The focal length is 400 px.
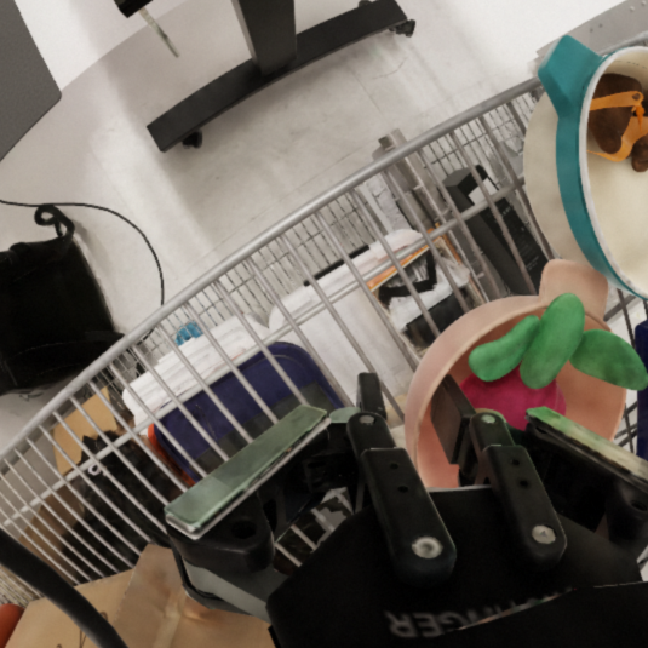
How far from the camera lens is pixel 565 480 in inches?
4.26

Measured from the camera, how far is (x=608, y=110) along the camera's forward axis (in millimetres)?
152

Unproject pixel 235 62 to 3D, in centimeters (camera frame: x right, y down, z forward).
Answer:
(-20.9, -61.3, 78.2)

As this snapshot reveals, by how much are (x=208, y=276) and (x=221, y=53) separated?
872 millimetres

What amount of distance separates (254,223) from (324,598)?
892 mm

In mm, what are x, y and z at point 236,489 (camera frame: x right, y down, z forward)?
(-19, 36, 81)

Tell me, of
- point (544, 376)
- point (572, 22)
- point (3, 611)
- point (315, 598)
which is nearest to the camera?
point (315, 598)

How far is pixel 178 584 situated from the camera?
21.4 centimetres

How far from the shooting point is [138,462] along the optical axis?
61.3 cm

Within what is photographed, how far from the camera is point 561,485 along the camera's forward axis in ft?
0.358

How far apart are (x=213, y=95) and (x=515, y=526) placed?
2.881 feet

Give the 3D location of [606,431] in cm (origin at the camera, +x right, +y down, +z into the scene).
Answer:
(15.2, 5.7, 17.2)

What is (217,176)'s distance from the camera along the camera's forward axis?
85.7cm

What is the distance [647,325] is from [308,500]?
227 mm

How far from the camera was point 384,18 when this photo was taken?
685mm

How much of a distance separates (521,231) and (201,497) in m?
0.721

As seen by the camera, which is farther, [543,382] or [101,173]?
[101,173]

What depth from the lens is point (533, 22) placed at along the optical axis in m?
0.759

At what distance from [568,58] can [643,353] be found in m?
0.182

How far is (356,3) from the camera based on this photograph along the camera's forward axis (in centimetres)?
74.9

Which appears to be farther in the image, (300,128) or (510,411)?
(300,128)

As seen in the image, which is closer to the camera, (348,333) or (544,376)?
(544,376)

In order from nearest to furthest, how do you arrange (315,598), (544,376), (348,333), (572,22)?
(315,598), (544,376), (348,333), (572,22)
